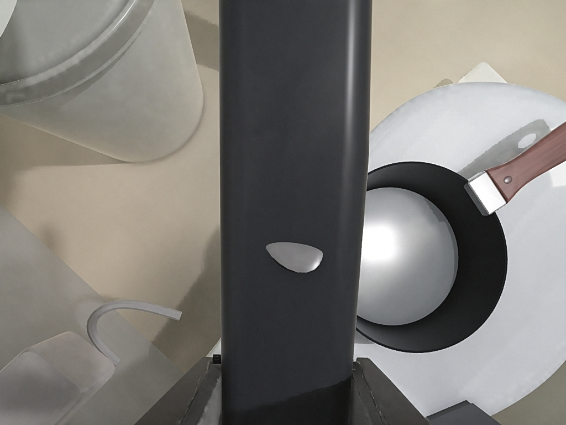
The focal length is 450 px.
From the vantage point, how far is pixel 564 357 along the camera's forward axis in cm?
52.4

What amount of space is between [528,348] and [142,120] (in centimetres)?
57.9

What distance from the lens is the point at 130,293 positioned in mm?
895

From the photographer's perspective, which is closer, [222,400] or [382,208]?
[222,400]

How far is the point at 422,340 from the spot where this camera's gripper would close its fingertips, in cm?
40.6

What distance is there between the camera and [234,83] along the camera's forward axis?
2.90 inches

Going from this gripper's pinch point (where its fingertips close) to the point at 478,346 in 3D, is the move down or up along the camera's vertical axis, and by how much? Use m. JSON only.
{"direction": "down", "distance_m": 0.119}

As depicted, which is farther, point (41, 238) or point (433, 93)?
point (41, 238)

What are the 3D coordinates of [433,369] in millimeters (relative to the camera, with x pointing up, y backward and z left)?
(-180, -517, -173)

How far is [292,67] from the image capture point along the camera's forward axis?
0.073 m

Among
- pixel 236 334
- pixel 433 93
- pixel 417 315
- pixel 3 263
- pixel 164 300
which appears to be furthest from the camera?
pixel 164 300

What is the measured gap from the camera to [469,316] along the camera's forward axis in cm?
46.1

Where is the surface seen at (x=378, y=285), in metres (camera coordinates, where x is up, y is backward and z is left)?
(-0.083, -0.510, -0.108)

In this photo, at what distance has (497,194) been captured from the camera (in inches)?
17.61

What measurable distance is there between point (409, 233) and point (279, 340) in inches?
18.24

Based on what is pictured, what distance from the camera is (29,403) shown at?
14.64 inches

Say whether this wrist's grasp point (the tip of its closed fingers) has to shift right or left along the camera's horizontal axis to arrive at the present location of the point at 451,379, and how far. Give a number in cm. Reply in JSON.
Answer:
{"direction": "right", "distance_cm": 19.3}

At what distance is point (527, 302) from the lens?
20.72 inches

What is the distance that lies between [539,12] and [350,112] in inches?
44.16

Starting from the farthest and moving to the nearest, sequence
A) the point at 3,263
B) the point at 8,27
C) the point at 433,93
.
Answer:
1. the point at 3,263
2. the point at 433,93
3. the point at 8,27

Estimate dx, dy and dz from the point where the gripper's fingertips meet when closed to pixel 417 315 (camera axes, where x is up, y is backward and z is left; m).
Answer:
(-0.082, -0.417, -0.152)

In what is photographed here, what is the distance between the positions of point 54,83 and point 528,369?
58.3 cm

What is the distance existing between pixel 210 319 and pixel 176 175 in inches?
11.76

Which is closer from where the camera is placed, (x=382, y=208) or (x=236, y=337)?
(x=236, y=337)

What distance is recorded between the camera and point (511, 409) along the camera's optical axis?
0.817 meters

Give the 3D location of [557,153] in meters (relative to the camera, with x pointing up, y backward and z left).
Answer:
(0.059, -0.449, -0.274)
